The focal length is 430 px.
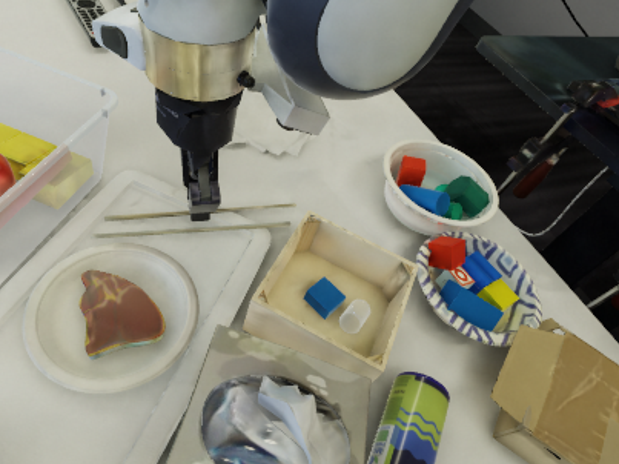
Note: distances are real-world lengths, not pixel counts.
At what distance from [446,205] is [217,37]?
34.4cm

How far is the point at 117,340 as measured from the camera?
364 millimetres

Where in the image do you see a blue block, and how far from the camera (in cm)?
[441, 203], 51.9 cm

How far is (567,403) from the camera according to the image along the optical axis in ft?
1.348

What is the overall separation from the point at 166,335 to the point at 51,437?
11.7 cm

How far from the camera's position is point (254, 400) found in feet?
0.853

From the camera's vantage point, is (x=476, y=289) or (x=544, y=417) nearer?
(x=544, y=417)

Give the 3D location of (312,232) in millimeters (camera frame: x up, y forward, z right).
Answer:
(-1, 476, 1)

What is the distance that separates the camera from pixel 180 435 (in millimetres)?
238

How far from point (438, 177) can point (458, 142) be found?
1629mm

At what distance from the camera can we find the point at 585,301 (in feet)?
5.075

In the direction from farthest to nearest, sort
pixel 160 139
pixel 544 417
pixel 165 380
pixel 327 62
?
1. pixel 160 139
2. pixel 544 417
3. pixel 165 380
4. pixel 327 62

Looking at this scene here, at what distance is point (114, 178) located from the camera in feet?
1.596

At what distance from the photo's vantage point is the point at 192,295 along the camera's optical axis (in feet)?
1.343

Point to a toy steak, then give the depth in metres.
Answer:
[120,324], 0.373 metres

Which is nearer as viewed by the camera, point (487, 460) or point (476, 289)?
point (487, 460)

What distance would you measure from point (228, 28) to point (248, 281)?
0.826ft

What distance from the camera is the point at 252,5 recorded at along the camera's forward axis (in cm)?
29.5

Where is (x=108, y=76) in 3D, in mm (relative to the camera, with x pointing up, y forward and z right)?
(235, 618, -305)
